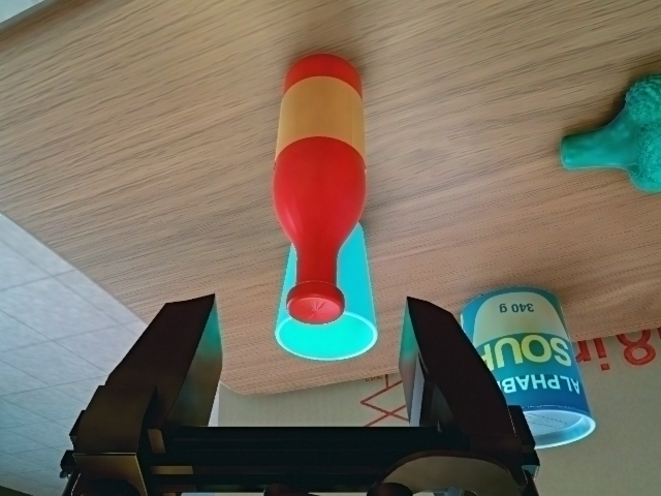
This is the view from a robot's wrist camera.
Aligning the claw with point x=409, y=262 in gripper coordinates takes 5.2cm right and 7.4cm down.
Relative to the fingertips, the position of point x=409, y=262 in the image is higher.
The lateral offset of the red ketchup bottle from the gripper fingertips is 0.2cm left.
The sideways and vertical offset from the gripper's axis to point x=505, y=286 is 11.4cm right and 9.6cm down.
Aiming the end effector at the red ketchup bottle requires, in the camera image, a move up.
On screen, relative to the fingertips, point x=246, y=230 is higher.
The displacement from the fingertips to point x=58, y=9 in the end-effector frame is 9.6cm left, 7.0cm up and 10.0cm forward.
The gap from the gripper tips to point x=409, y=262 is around 17.6cm.
